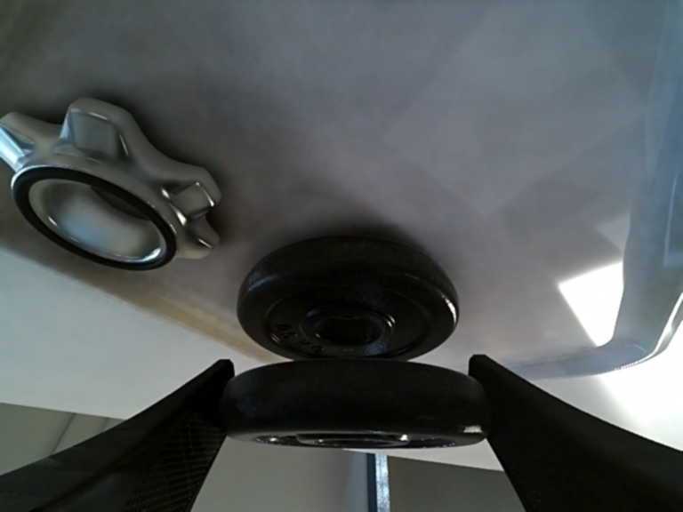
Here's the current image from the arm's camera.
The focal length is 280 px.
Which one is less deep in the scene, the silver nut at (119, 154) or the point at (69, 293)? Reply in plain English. Of the point at (69, 293) and the silver nut at (119, 154), the one nearer the lens is the silver nut at (119, 154).
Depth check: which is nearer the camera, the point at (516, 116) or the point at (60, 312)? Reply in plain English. From the camera's viewpoint, the closer of the point at (516, 116) and the point at (60, 312) is the point at (516, 116).
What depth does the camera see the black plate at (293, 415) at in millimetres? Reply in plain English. In camera coordinates, the black plate at (293, 415) has a depth of 68mm.
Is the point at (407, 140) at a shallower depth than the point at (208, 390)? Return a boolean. True
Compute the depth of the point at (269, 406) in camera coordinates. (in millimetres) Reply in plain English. The distance from the camera to the point at (269, 406) is 70mm.
